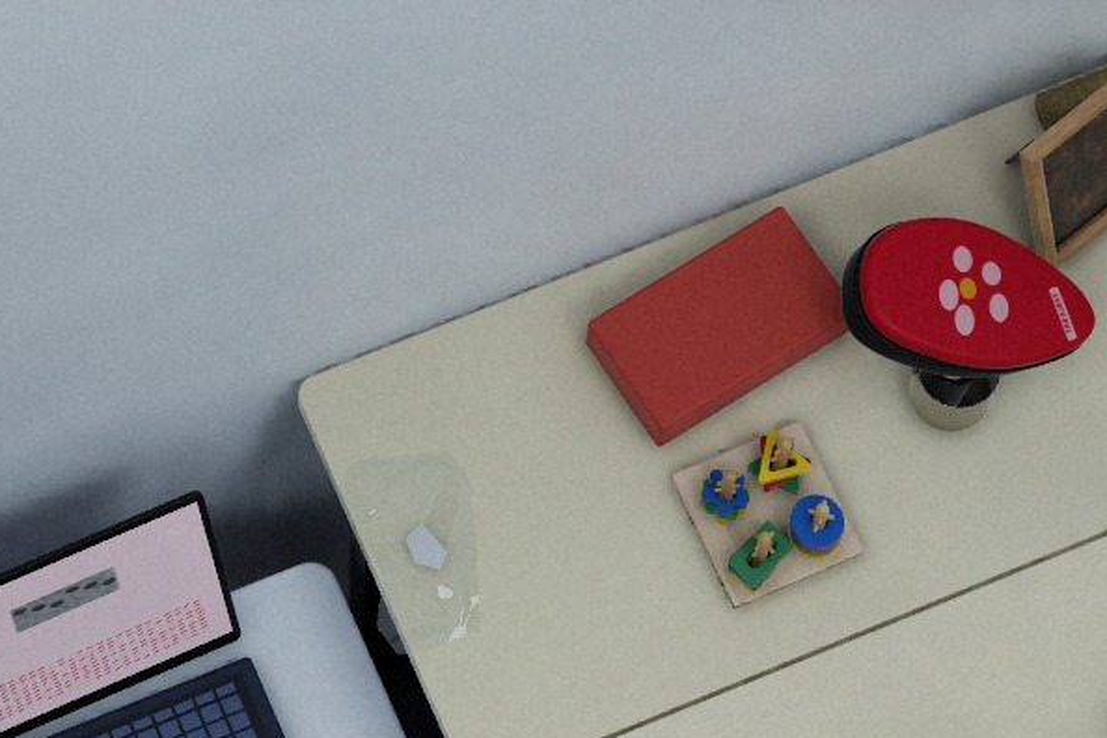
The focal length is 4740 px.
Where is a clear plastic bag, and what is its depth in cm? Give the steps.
Pixel: (405, 494)
Opposite edges: (394, 456), (449, 640)
Apparent size = sqrt((449 - 394)**2 + (640 - 456)**2) = 192 px
True size ~ 16.8 cm
Depth = focal length * true size / apparent size = 4740 * 16.8 / 192 = 414.8 cm
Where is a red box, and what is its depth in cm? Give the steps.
Pixel: (662, 368)
Opposite edges: (617, 389), (822, 262)
Apparent size = sqrt((822 - 617)**2 + (389 - 262)**2) = 241 px
True size ~ 20.5 cm
Depth = focal length * true size / apparent size = 4740 * 20.5 / 241 = 403.2 cm
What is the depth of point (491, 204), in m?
3.833
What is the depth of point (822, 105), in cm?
394.9
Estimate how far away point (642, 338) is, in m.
3.989
